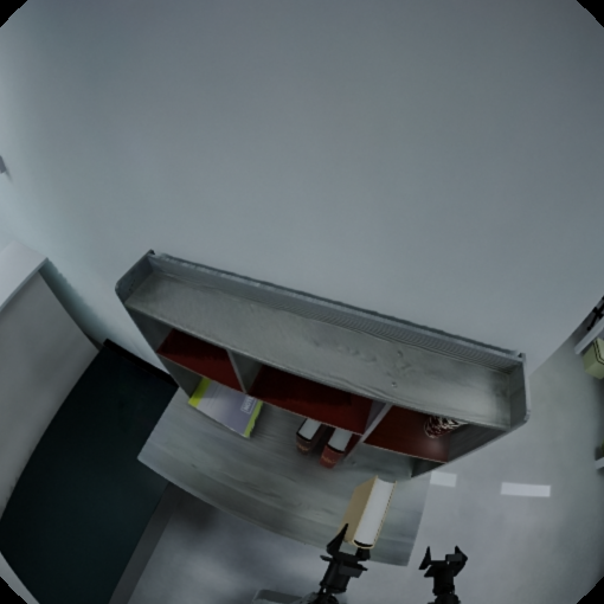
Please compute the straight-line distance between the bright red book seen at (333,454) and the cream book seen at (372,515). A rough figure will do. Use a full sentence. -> A string stretched from the bright red book seen at (333,454) to the cream book seen at (372,515) would measure 24 cm.
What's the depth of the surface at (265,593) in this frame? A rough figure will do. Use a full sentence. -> Along the camera's viewing axis, the surface at (265,593) is 81 cm out.
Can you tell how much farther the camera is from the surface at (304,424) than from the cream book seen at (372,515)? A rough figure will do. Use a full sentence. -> From the camera, the surface at (304,424) is more distant than the cream book seen at (372,515) by 30 cm.
